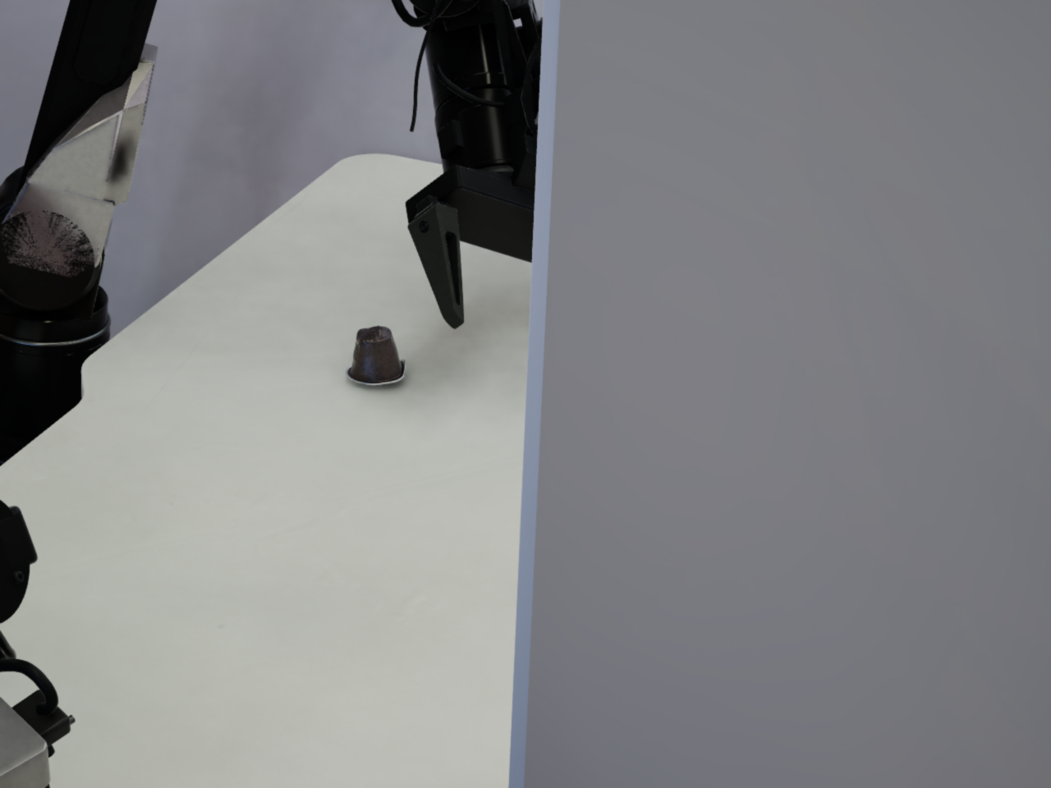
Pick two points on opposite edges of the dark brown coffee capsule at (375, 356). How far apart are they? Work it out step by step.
Real span ≈ 3.5 cm
Edge pixels: (375, 326), (375, 384)
Span in pixels = 384 − 326 = 58 px
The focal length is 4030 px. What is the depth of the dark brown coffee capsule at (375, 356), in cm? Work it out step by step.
Depth = focal length × real span ÷ span in pixels = 4030 × 3.5 ÷ 58 = 243.2 cm
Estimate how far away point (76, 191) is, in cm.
240.7
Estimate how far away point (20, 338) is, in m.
2.453
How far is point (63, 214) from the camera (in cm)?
241.3
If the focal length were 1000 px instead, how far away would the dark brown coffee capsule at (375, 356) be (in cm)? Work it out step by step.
Depth = focal length × real span ÷ span in pixels = 1000 × 3.5 ÷ 58 = 60.3 cm
